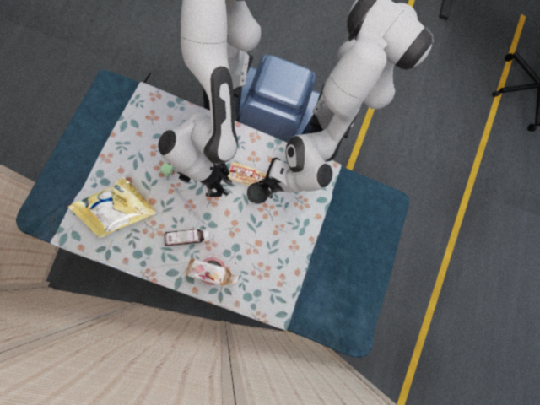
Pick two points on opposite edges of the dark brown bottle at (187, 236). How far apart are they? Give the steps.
True size ≈ 14.2 cm
Endpoints: (164, 239), (204, 235)
Apparent size = √((204 - 164)² + (239 - 235)²) = 40 px
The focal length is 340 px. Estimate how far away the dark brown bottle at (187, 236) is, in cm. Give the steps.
Distance = focal length · true size / apparent size = 340 · 14.2 / 40 = 120.7 cm
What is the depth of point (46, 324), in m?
1.03
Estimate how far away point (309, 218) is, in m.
1.39
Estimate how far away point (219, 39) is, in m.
0.80
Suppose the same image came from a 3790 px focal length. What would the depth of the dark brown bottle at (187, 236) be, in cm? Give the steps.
Distance = focal length · true size / apparent size = 3790 · 14.2 / 40 = 1345.5 cm
